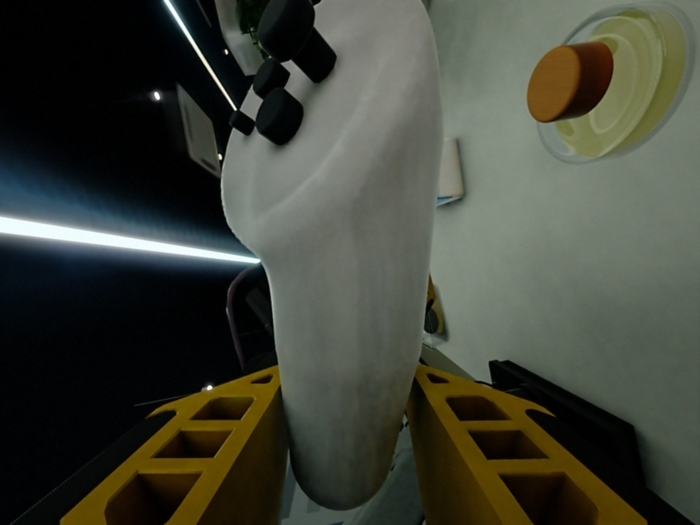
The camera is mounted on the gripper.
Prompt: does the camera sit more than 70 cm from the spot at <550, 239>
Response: no

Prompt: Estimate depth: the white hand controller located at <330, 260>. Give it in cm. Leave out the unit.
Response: 5.1

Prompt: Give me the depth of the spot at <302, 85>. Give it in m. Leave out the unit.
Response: 0.062

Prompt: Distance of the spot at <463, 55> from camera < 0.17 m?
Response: no

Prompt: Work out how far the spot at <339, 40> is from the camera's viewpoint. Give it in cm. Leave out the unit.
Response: 5.7

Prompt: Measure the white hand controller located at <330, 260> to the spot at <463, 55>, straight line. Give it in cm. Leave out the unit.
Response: 48.5

